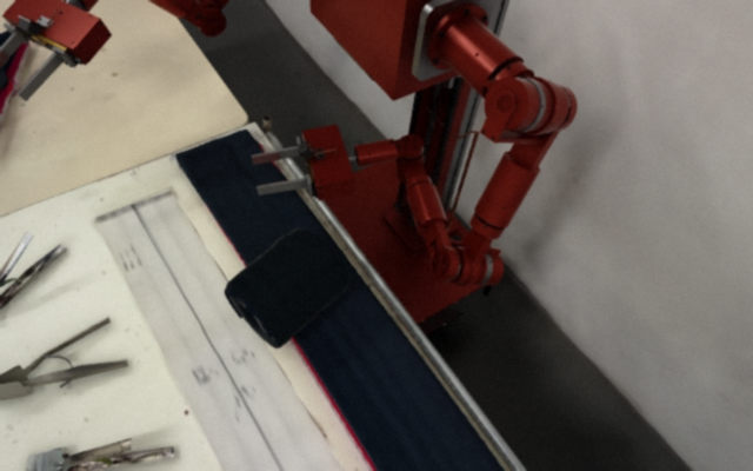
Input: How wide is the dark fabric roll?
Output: 18.5 cm
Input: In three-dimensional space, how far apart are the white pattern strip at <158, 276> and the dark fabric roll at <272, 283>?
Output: 28.8 cm
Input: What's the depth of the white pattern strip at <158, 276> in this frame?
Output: 108.0 cm
